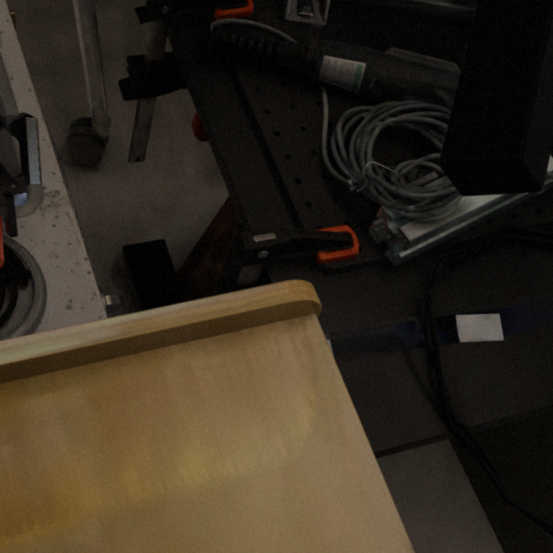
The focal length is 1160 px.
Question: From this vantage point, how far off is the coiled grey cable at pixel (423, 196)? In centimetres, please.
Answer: About 90.2 centimeters.

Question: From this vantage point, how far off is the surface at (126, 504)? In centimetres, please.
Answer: About 49.9 centimeters.

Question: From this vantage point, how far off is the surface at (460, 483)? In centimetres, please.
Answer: About 165.6 centimeters.

